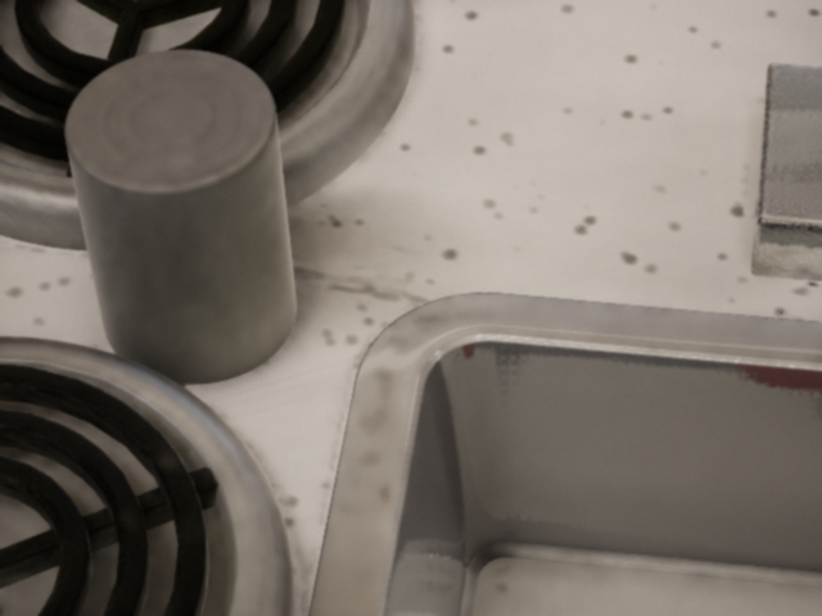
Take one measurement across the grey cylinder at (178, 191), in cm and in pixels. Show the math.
Actual size: about 7.3 cm
Edge pixels: (161, 51), (203, 383)
Apparent size = sqrt((203 - 161)^2 + (383 - 51)^2) = 335 px
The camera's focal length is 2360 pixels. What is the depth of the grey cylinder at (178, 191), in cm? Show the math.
Depth = focal length * actual size / apparent size = 2360 * 7.3 / 335 = 51.4 cm
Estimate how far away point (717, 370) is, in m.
0.51
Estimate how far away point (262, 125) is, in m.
0.48
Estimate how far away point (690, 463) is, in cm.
53.4
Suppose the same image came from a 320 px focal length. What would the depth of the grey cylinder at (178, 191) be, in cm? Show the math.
Depth = focal length * actual size / apparent size = 320 * 7.3 / 335 = 7.0 cm
